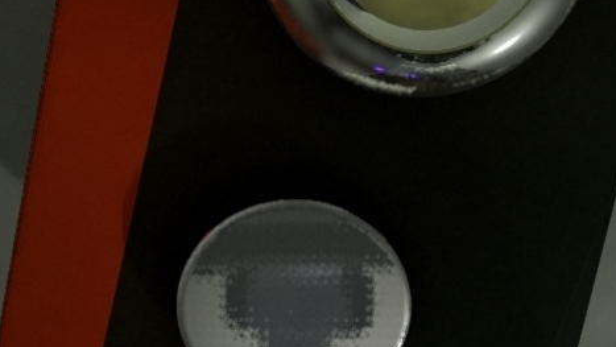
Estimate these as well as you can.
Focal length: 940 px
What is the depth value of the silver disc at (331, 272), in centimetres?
about 24.7 centimetres
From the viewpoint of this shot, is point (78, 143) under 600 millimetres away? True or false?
true
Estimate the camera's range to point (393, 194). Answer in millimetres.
about 258 millimetres
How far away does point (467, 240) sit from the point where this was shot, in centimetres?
about 26.2 centimetres
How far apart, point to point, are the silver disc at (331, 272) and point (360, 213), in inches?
about 0.7 inches
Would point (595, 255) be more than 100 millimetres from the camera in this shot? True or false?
true
